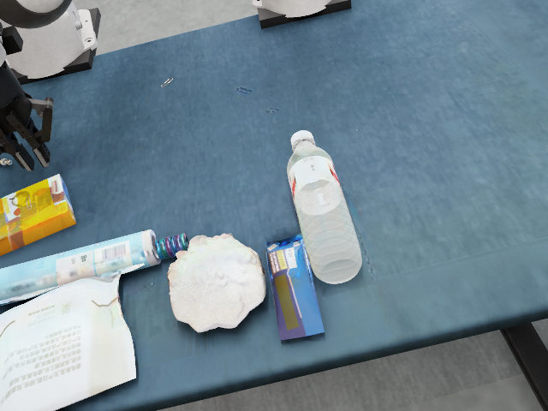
Edge to edge, the clear plastic bottle at pixel <339, 245> spans 6 centimeters.
From the lens, the blue snack packet at pixel <284, 282> is about 70 centimeters away.
Going straight from the blue snack packet at pixel <284, 282> to the light blue tube at pixel <123, 253> covers 21 centimeters.
The distance between the lens and the clear plastic bottle at pixel <339, 245> is 68 centimeters.
The camera sees the light blue tube at pixel <123, 253> at a depth of 75 centimeters.
